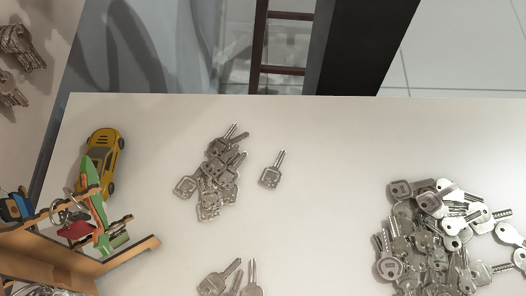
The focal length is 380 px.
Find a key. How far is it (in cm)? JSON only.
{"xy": [478, 264], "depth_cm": 35.3}
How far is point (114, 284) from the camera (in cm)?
34.8
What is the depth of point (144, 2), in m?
0.76
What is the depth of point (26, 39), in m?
0.34
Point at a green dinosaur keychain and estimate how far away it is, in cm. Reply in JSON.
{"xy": [97, 207], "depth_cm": 26.2}
